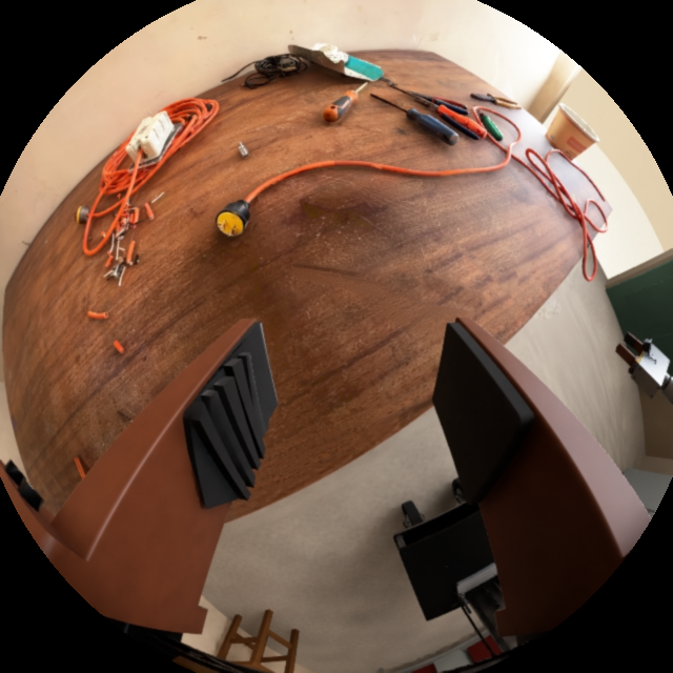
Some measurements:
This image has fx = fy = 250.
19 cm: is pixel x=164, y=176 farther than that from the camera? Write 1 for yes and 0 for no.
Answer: 1
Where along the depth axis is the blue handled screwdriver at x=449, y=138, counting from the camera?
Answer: Approx. 28.2 cm
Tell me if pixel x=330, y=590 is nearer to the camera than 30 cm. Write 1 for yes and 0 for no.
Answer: 0
